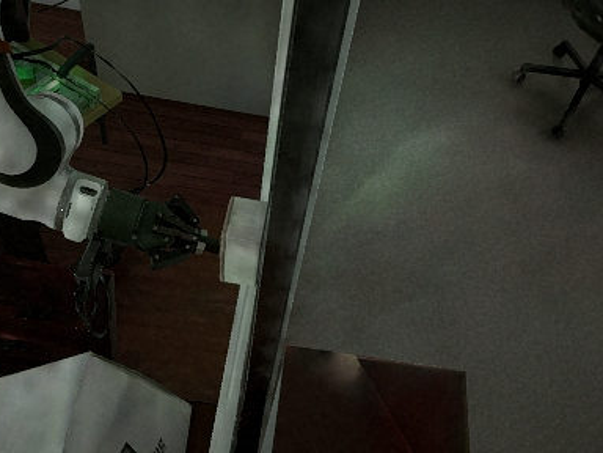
What is the distance between the camera and the spot at pixel (x=437, y=395), in metres?

1.29 m

When you look at this picture and think about how far things are from the camera, which would you say is nearer, the spot at pixel (x=109, y=73) or the spot at pixel (x=410, y=392)?

The spot at pixel (x=410, y=392)

Checking: how far is the spot at pixel (x=344, y=254) from my camera right now, in metres?

2.29 m

Which is closer to the camera if you compare the spot at pixel (x=165, y=315) and the spot at pixel (x=339, y=197)?

The spot at pixel (x=165, y=315)

What's the camera's distance to the spot at pixel (x=486, y=298), in metres?

2.25 m

How far would I have to move to get from the spot at pixel (x=437, y=395) to the spot at pixel (x=344, y=254) in a straight line, in metres?

1.03 m

